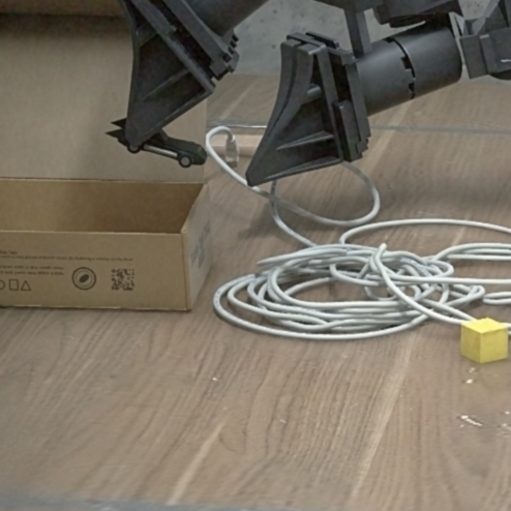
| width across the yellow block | 0.03 meters |
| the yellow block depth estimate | 1.81 meters |
